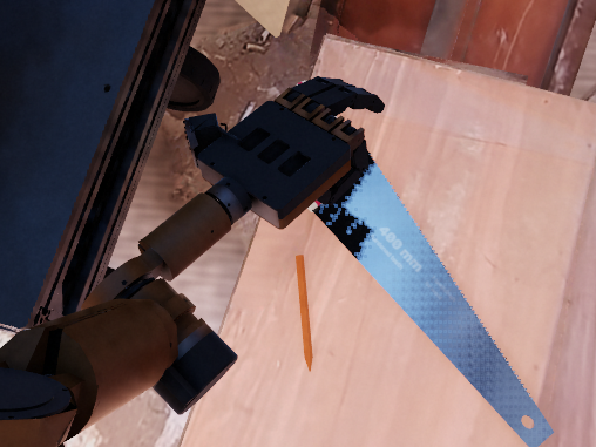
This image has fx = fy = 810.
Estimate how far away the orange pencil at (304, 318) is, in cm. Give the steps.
Real span ~ 15.0 cm
Opposite edges: (299, 254), (309, 371)
Span in pixels = sqrt((309 - 299)**2 + (371 - 254)**2) = 117 px
Depth = focal length * real span / span in pixels = 810 * 15.0 / 117 = 103.8 cm
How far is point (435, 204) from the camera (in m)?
1.068
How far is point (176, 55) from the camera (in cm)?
101.6
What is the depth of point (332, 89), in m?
0.961
